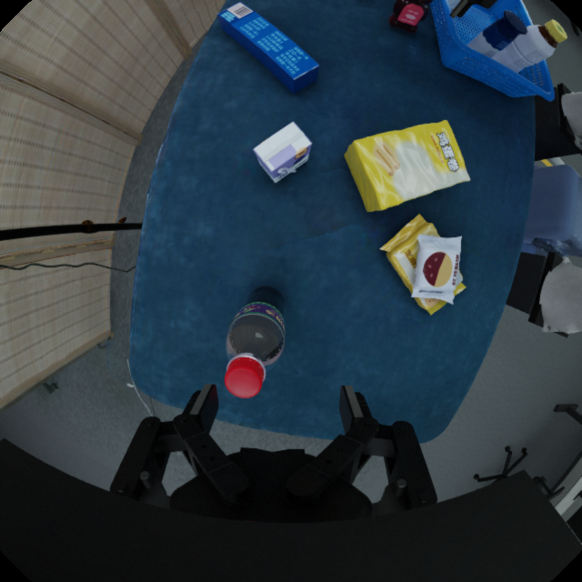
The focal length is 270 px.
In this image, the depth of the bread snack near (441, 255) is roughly 350 mm.
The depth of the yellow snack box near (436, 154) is 305 mm.
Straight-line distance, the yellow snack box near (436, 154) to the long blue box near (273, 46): 293 mm.
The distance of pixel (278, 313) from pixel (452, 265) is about 269 mm.
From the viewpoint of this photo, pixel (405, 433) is 117 mm away.
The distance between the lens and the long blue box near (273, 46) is 289 mm.
